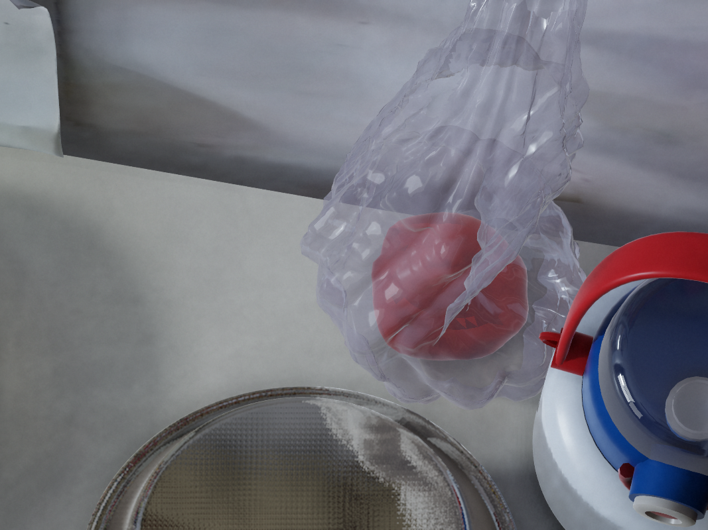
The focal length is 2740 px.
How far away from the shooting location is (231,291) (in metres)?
1.09

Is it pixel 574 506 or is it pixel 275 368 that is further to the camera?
pixel 275 368

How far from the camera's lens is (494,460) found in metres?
1.07

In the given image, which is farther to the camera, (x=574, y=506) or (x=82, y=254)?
(x=82, y=254)

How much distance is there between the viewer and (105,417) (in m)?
1.08

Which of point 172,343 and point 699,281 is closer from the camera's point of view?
point 699,281

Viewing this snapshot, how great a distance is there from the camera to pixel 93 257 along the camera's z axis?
1.10 metres

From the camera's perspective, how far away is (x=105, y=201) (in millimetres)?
1104

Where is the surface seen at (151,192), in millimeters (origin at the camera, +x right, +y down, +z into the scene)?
(-82, -29, 1105)

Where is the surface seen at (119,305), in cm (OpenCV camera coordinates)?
(-9.4, 1.6, 109.2)

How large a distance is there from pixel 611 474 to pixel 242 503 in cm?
13.2

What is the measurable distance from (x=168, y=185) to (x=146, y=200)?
0.01 metres

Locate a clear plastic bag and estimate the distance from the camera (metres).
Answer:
(434, 265), 0.923 metres

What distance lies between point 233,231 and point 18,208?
0.09 meters

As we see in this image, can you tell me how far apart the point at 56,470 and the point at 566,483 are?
8.18 inches

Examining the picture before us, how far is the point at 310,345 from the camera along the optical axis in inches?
42.82

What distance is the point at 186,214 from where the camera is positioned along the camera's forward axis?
110.3 cm

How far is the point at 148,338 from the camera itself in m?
1.09
